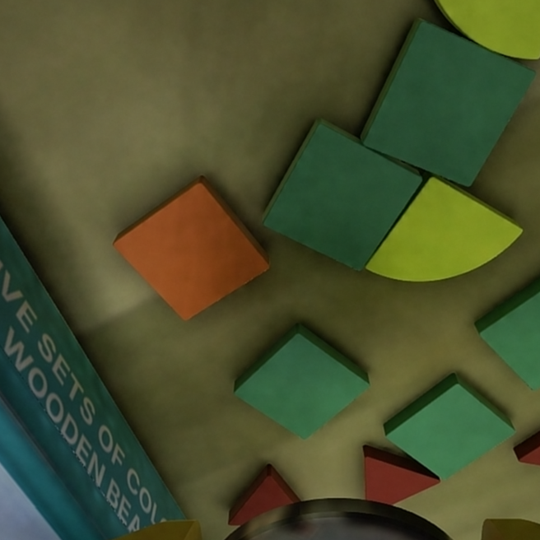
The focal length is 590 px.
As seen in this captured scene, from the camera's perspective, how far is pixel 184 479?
0.177 meters

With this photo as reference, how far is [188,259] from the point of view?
0.135 metres

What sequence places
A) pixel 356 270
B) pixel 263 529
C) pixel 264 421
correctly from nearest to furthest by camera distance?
1. pixel 263 529
2. pixel 356 270
3. pixel 264 421

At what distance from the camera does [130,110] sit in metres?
0.124

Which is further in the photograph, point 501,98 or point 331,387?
point 331,387

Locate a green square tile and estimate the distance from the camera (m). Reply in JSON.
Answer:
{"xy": [285, 384], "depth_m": 0.152}

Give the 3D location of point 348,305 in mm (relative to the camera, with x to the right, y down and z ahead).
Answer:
(20, 9, 147)

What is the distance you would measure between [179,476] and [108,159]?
9.8 cm

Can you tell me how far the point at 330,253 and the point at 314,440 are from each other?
0.208 feet

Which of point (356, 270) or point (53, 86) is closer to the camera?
point (53, 86)

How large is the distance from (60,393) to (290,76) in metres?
0.085

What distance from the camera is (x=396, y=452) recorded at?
0.171 metres

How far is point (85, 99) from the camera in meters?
0.123

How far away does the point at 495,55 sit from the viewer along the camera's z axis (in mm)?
113

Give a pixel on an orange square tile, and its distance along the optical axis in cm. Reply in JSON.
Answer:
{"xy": [198, 222], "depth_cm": 13.0}

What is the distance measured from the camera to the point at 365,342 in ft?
0.500

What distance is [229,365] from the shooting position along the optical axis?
156 mm

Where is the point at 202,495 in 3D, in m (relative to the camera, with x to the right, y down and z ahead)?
(-0.020, 0.069, 0.181)

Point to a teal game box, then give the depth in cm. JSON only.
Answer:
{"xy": [26, 319], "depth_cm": 13.0}

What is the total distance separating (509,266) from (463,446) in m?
0.054
